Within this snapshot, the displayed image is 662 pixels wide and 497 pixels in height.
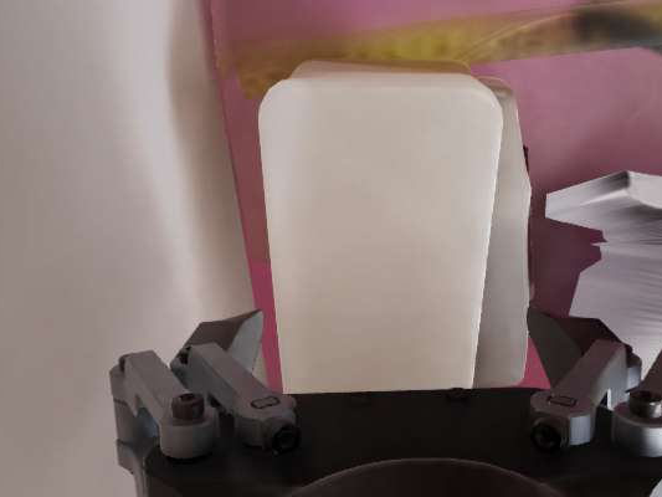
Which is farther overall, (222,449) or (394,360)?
(394,360)

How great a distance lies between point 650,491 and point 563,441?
14 mm

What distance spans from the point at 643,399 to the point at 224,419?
0.246 ft

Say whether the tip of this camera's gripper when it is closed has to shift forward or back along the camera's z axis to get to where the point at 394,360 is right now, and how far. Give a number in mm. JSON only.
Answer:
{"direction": "forward", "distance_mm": 31}

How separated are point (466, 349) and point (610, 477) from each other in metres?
0.15

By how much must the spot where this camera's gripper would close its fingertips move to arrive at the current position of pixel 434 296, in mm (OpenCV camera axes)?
(16, -4, 19)

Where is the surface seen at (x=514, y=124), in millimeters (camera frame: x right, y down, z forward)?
(69, -46, 263)

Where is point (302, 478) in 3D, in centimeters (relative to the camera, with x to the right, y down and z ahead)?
(-0.5, 3.7, 11.3)

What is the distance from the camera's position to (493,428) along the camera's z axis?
0.414 ft

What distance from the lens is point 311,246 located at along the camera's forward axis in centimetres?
25.0

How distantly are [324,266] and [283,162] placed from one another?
0.133ft

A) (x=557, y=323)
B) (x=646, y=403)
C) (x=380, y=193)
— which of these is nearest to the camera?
(x=646, y=403)

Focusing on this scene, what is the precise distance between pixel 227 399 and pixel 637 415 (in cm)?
7.3

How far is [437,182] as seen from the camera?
0.24 meters

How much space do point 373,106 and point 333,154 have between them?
0.069ft

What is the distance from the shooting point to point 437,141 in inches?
9.18

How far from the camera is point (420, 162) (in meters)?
0.24

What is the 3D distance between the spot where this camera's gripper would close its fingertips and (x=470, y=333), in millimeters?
40

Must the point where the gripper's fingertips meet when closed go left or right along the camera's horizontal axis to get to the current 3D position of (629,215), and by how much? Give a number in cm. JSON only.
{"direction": "right", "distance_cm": 10.0}

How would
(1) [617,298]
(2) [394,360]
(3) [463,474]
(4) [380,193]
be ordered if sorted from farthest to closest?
(1) [617,298] > (2) [394,360] > (4) [380,193] > (3) [463,474]

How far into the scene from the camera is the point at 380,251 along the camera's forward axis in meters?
0.25

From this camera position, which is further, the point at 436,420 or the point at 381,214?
the point at 381,214

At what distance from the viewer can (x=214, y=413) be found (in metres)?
0.12

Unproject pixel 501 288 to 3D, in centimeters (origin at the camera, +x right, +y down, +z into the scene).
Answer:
(7.0, 1.7, 28.8)

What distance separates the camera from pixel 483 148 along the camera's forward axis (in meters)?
0.23

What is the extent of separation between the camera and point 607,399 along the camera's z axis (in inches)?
5.59

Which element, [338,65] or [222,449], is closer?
[222,449]
